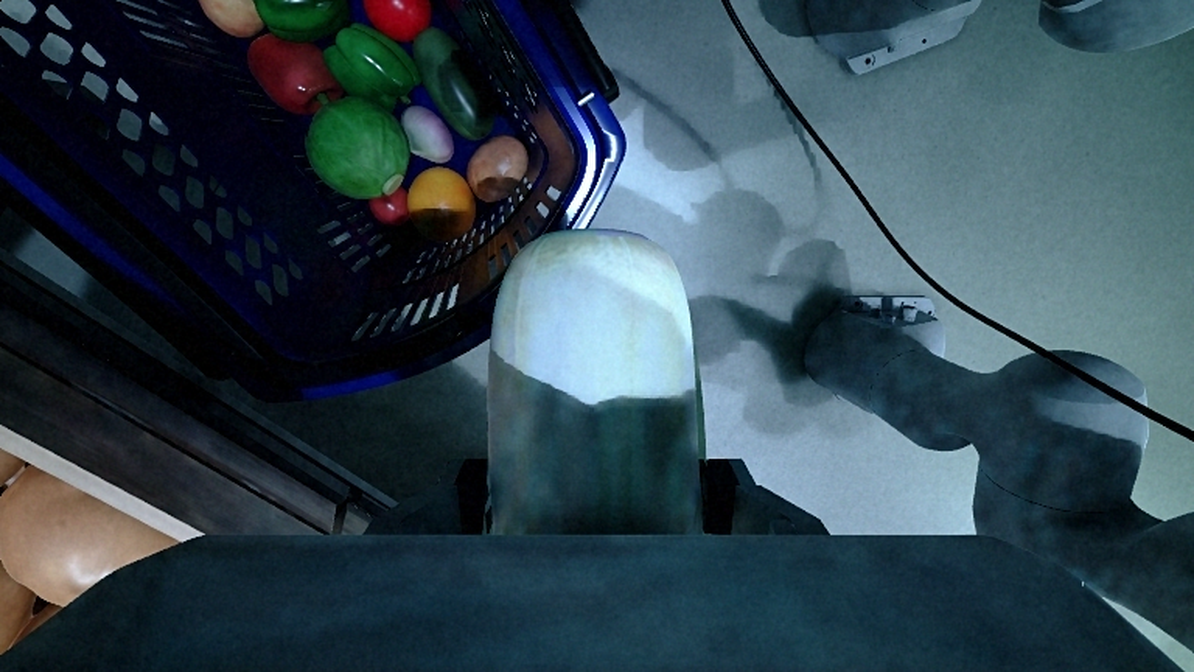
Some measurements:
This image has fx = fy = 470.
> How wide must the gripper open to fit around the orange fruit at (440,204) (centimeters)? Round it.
Somewhere near 8 centimeters.
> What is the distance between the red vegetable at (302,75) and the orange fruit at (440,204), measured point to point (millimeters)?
Looks like 181 millimeters.
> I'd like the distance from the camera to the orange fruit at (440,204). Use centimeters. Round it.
It's 55 centimeters away.
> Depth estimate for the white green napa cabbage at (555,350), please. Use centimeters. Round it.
12 centimeters, roughly.
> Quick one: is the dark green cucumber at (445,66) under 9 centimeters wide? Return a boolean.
True
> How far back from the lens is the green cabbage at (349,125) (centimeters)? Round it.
48 centimeters or so.
